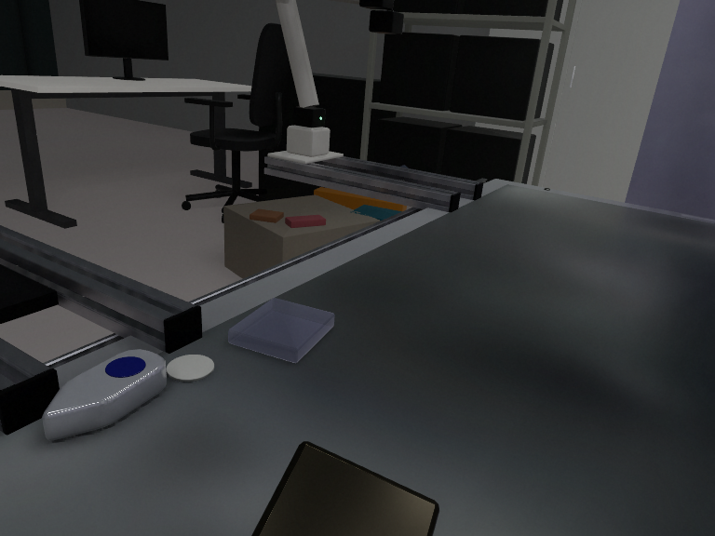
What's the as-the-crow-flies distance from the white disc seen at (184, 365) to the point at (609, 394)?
0.285 m
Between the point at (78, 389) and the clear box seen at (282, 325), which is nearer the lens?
the point at (78, 389)
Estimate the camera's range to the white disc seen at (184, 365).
0.340 m
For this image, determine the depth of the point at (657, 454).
0.300 m
